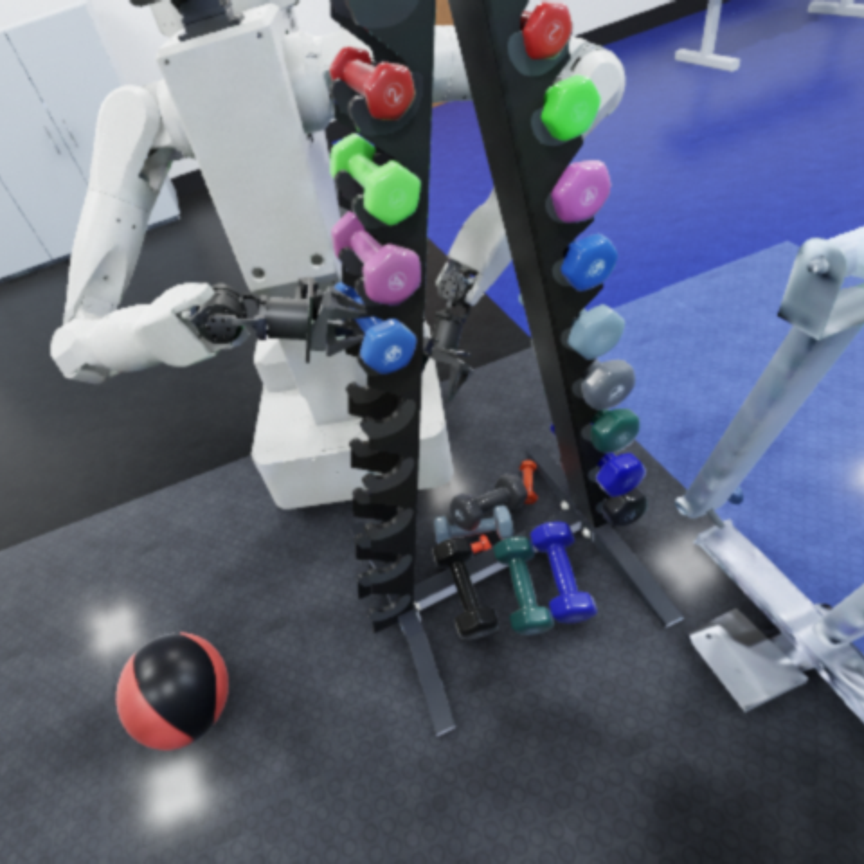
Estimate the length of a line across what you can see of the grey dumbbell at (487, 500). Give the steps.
True size ≈ 20.2 cm
Opposite edges: (451, 518), (523, 484)
Apparent size = √((523 - 451)² + (518 - 484)²) = 80 px
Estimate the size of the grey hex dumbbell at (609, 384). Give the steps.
True size ≈ 8.7 cm
Opposite edges: (581, 384), (634, 384)
Apparent size = 634 - 581 = 53 px
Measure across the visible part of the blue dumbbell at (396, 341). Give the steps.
True size ≈ 7.2 cm
Opposite edges: (362, 347), (415, 339)
Apparent size = √((415 - 362)² + (347 - 339)²) = 54 px
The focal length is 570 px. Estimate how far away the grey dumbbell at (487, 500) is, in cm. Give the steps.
Distance from the camera = focal length · true size / apparent size = 570 · 20.2 / 80 = 143.9 cm
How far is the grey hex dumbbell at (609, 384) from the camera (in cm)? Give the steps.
Distance from the camera = focal length · true size / apparent size = 570 · 8.7 / 53 = 93.6 cm
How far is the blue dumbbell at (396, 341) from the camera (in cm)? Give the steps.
Distance from the camera = focal length · true size / apparent size = 570 · 7.2 / 54 = 76.0 cm
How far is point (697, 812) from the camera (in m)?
0.956
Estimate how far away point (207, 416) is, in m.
2.041
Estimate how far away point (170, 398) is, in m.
2.177
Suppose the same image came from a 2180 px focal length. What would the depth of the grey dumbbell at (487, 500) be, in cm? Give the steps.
Distance from the camera = focal length · true size / apparent size = 2180 · 20.2 / 80 = 550.5 cm
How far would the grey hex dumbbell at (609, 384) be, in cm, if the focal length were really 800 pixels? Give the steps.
Distance from the camera = focal length · true size / apparent size = 800 · 8.7 / 53 = 131.3 cm
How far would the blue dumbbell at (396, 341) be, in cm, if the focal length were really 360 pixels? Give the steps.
Distance from the camera = focal length · true size / apparent size = 360 · 7.2 / 54 = 48.0 cm
